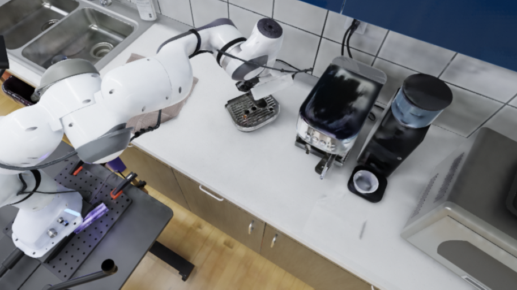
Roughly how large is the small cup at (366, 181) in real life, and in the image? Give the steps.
Physical size ~ 7.3 cm
Endpoints: (354, 181), (378, 181)
Apparent size = 378 - 354 = 24 px
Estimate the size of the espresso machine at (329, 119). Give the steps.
Physical size ~ 33.7 cm
Endpoints: (312, 153), (360, 61)
Apparent size = sqrt((360 - 312)**2 + (153 - 61)**2) = 104 px
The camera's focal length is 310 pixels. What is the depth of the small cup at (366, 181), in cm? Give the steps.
Depth = focal length * physical size / apparent size = 310 * 7.3 / 24 = 94.3 cm
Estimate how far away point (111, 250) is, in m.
0.987
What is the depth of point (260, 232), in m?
1.261
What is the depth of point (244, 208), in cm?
100.0
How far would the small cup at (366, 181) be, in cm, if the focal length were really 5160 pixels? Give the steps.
Depth = focal length * physical size / apparent size = 5160 * 7.3 / 24 = 1569.5 cm
